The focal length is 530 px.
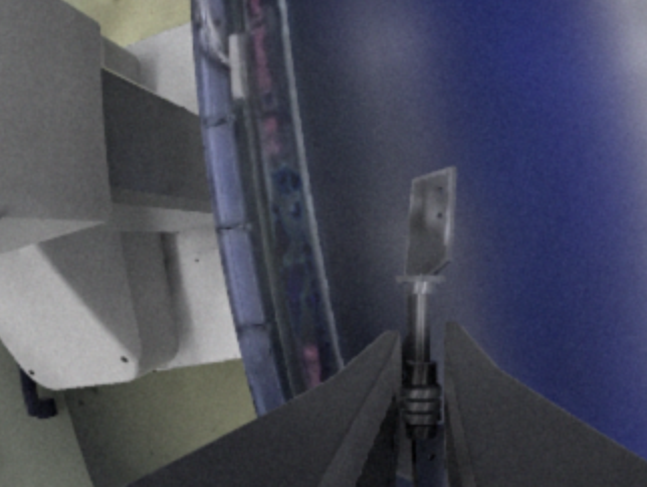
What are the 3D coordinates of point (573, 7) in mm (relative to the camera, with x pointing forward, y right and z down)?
(143, 77, -77)

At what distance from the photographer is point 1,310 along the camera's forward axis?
2.008 ft

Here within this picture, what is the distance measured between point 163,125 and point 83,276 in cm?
22.0

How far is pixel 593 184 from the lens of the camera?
0.143m

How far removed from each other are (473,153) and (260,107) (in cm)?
7.0

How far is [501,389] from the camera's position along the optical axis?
0.208ft

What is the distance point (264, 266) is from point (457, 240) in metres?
0.062

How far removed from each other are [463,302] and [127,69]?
0.716 metres

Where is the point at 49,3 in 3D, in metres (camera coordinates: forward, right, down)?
(0.315, -0.203, -0.163)

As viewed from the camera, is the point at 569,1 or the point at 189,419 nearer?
the point at 569,1

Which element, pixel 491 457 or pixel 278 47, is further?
pixel 278 47

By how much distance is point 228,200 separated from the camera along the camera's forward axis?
17.2cm

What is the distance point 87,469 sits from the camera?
3.600ft

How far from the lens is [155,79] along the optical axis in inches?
29.70

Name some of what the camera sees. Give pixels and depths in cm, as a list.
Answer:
- silver metal hinge bracket (437, 240): 10.9 cm

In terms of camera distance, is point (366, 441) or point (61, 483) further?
point (61, 483)

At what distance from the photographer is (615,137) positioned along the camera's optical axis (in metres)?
0.141

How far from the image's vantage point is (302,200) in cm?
16.4
